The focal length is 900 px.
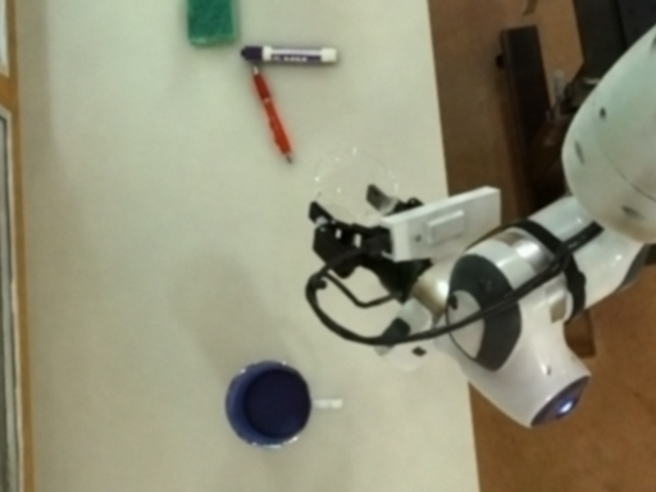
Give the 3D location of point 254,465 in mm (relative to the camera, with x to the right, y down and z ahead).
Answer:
(-89, 265, 1071)

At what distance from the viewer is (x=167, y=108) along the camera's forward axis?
1.154m

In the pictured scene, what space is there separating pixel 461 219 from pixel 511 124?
1.118 metres

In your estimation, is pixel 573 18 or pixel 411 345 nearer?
pixel 411 345

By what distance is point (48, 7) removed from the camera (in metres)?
1.188

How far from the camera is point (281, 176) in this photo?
3.707ft

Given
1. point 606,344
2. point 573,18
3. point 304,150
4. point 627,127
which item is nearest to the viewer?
point 627,127

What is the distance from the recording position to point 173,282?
111.5 centimetres

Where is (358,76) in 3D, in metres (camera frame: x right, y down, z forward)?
(0.038, -0.215, 1.146)

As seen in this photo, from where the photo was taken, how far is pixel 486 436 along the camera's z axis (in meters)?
1.808

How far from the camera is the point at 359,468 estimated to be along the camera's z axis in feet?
3.488

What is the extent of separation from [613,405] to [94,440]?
3.686 feet

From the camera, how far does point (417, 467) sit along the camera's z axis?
105.9 centimetres

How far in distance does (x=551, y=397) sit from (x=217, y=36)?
642 mm

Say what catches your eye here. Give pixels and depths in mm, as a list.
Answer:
- white mug (265, 393): 1081 mm
- clear cup (358, 176): 1019 mm

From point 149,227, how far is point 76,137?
15.4 centimetres

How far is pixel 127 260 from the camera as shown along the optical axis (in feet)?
3.685

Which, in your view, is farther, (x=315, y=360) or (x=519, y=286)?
(x=315, y=360)
